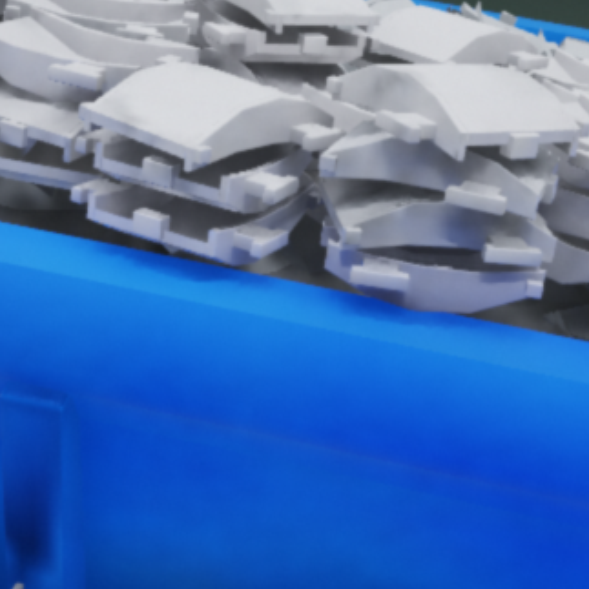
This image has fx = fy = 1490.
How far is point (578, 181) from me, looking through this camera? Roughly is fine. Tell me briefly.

Close to 22 centimetres.

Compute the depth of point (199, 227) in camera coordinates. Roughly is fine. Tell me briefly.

Maybe 22 centimetres.

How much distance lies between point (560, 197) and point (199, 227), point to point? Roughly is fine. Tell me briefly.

Roughly 5 centimetres in a straight line.

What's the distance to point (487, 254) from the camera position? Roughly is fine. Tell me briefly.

Looks like 20 centimetres.

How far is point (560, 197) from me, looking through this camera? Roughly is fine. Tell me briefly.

Somewhere near 22 centimetres.

